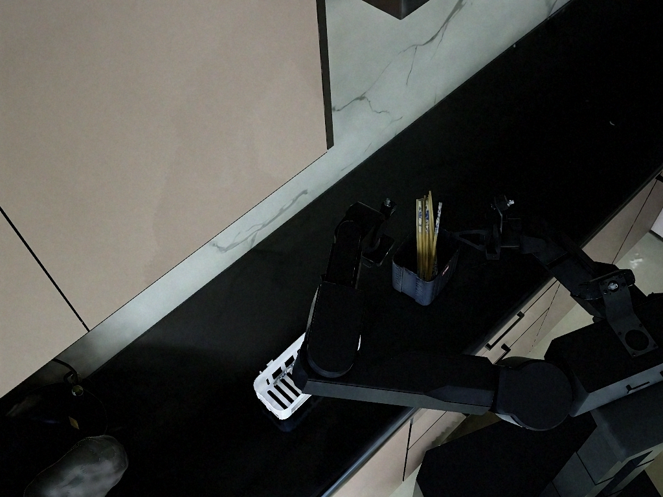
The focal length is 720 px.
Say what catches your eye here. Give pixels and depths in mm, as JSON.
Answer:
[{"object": "white slotted tray", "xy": [269, 401], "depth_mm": 1565}]

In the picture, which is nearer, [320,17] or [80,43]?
[80,43]

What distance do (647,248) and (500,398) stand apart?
1772mm

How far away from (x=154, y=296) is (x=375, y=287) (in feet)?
1.677

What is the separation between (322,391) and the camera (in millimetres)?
1206

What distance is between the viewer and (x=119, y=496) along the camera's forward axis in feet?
4.835

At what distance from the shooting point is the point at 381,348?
1.628 metres

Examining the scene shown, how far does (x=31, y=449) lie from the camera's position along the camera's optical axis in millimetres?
1402

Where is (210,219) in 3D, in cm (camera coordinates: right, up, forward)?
(-18.2, 4.3, 108.7)

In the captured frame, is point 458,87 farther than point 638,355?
Yes

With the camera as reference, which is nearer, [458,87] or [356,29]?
[356,29]

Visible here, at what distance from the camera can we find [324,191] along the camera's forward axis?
1875mm

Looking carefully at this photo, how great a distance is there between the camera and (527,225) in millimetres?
1597

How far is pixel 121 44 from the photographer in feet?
2.532

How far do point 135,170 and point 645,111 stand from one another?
156.7 cm

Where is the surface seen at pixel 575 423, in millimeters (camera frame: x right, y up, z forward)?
(713, -513, 2113)

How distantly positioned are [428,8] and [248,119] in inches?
33.95

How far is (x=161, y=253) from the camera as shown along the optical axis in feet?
3.448
